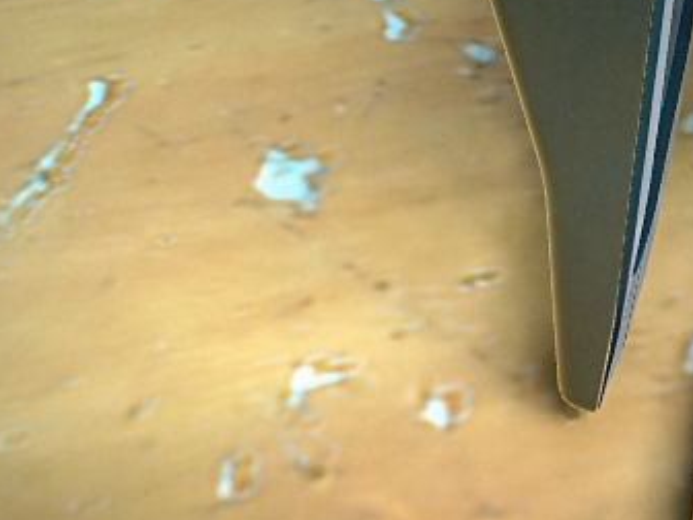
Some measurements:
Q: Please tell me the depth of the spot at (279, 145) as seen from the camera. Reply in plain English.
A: I'd say 7.0 in.
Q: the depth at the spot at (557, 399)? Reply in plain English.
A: That's 5.9 in.
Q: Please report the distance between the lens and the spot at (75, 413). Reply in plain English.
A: Somewhere near 5.9 in.
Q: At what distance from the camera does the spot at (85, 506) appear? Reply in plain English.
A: Somewhere near 5.6 in.
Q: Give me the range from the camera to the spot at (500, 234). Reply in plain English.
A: Estimated at 6.6 in.
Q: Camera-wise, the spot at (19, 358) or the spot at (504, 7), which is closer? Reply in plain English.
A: I'd say the spot at (504, 7).
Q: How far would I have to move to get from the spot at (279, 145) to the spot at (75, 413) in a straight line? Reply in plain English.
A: That's roughly 1.9 in.
